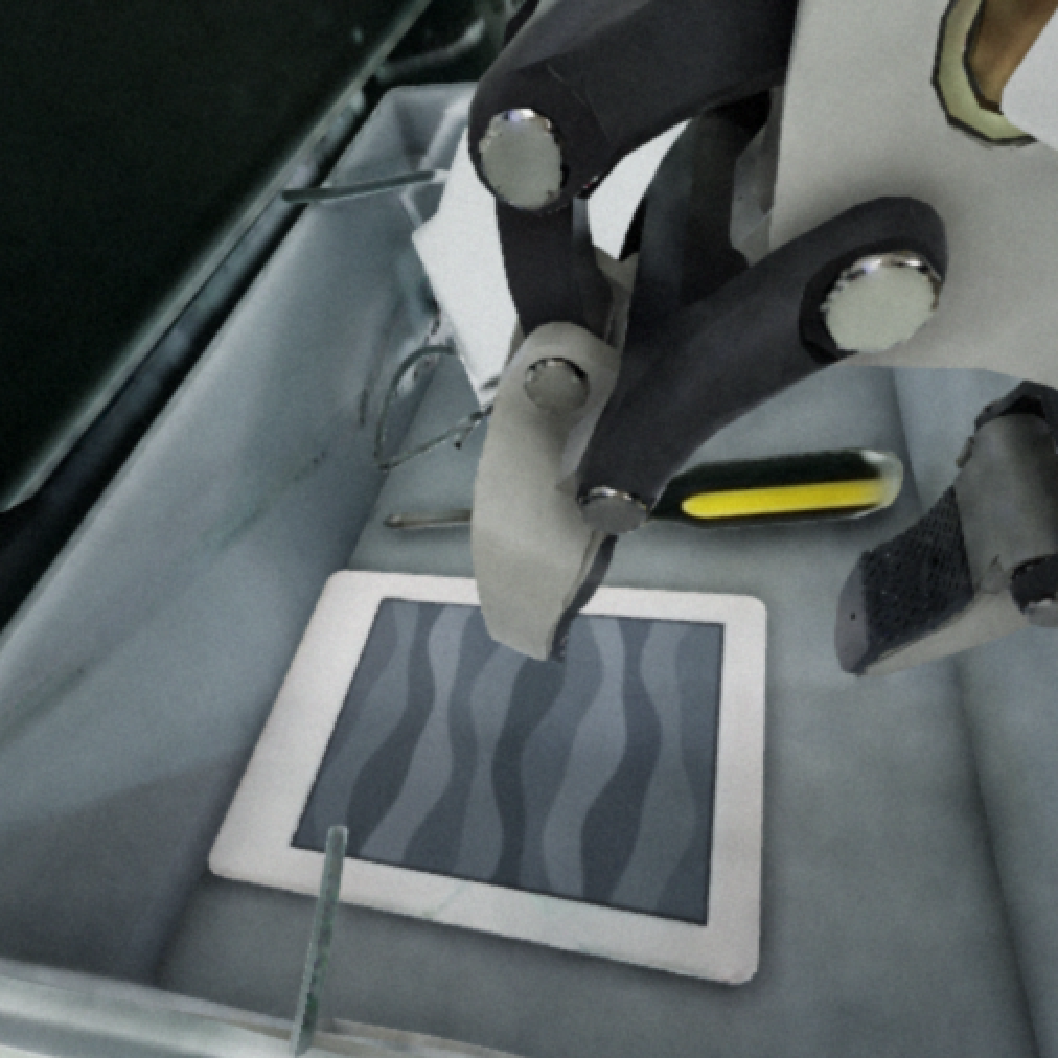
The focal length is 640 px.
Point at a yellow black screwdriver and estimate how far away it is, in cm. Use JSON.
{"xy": [766, 502], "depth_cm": 22.0}
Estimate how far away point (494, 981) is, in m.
0.172
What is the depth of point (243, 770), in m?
0.215
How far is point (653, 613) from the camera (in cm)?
21.5
